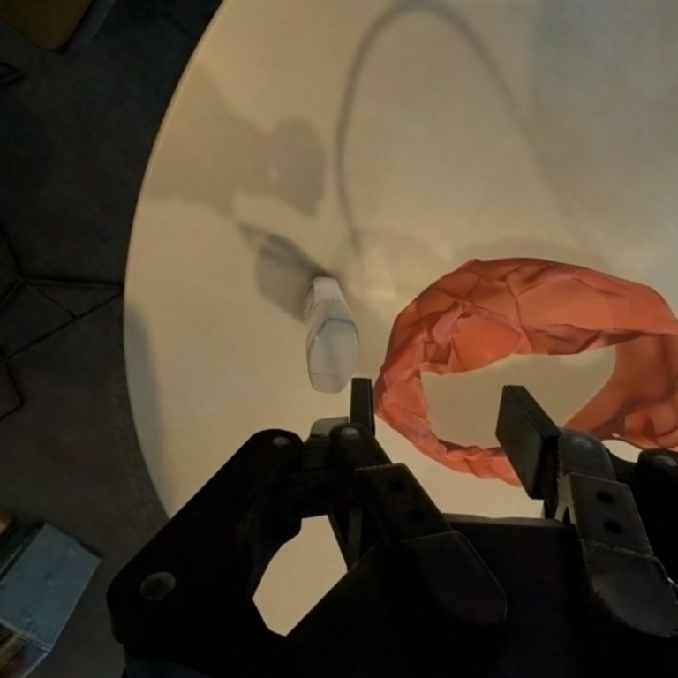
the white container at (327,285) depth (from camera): 33.1 cm
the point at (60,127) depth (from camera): 127.0 cm
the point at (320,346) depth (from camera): 25.7 cm
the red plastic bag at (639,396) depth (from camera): 38.4 cm
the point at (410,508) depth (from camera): 8.8 cm
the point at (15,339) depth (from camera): 145.3 cm
